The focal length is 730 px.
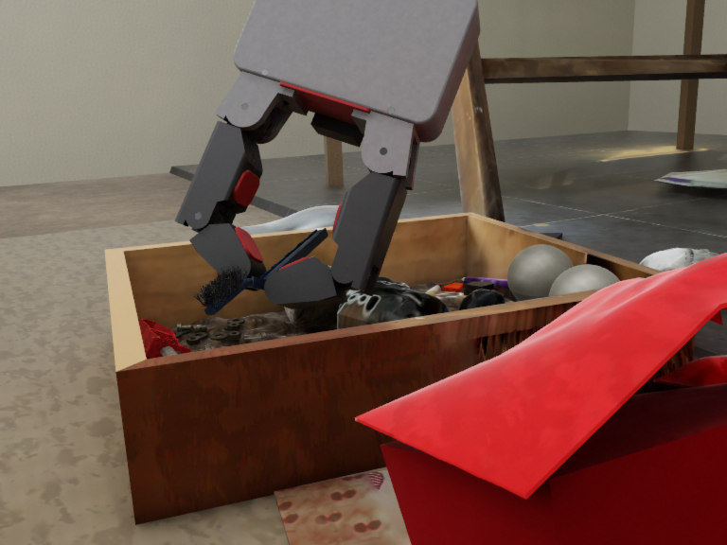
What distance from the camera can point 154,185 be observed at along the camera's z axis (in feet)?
6.680

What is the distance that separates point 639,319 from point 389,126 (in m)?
0.329

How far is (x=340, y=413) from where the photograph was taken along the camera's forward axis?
1.550ft

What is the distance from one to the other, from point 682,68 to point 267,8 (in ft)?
2.522

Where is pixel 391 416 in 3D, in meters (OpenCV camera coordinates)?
(0.013, 0.067, 0.334)

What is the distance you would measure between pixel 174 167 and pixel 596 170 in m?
1.287

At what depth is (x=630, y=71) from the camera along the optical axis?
3.452 ft

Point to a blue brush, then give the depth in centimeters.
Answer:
(233, 287), 52.6 centimeters

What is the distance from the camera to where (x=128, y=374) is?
1.375 feet

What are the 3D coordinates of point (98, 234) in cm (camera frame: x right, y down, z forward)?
(-49.8, -7.2, 136.4)

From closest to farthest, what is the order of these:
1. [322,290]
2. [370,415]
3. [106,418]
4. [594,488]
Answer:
[594,488] → [370,415] → [322,290] → [106,418]

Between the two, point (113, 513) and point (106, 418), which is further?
point (106, 418)

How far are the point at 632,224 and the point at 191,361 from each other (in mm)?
936

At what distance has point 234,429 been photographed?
1.474 ft

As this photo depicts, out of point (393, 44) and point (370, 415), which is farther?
point (393, 44)

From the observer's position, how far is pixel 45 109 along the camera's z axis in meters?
2.150

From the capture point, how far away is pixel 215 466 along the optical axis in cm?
45.1

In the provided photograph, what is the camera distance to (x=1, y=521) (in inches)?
17.74
